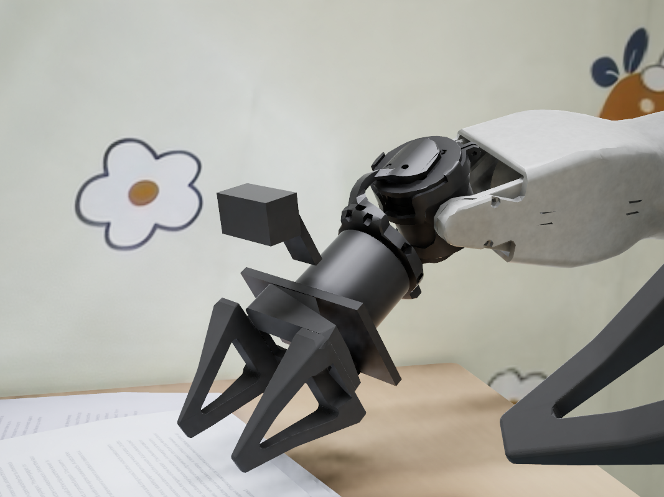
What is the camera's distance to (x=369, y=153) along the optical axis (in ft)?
2.21

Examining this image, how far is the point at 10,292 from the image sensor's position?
2.039ft

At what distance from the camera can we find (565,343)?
785 mm

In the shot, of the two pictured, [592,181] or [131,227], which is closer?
[592,181]

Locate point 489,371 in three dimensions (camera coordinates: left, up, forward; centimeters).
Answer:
(-14.6, -11.4, 76.5)

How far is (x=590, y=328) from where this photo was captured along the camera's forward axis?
0.80m

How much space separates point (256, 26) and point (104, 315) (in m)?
0.25

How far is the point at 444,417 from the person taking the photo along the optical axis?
0.62m

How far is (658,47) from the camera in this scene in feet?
2.52

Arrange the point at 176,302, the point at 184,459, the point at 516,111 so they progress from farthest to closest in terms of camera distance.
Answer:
the point at 516,111 → the point at 176,302 → the point at 184,459

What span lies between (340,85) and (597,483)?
1.138ft

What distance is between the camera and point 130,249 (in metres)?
0.64

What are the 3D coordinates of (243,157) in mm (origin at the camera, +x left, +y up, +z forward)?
(69, 70, 640)

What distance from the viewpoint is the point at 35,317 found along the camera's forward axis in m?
0.63

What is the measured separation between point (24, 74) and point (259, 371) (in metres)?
0.27

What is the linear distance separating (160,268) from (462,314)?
270mm

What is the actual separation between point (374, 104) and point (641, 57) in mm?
282

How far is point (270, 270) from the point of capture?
67.0 centimetres

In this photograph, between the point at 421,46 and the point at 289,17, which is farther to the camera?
the point at 421,46

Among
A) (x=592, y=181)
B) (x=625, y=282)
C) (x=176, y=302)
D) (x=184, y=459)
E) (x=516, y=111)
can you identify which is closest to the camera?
(x=184, y=459)

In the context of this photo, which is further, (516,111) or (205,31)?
(516,111)

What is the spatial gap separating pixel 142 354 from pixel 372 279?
0.25m

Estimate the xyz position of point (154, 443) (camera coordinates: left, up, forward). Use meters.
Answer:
(0.112, -0.123, 0.523)
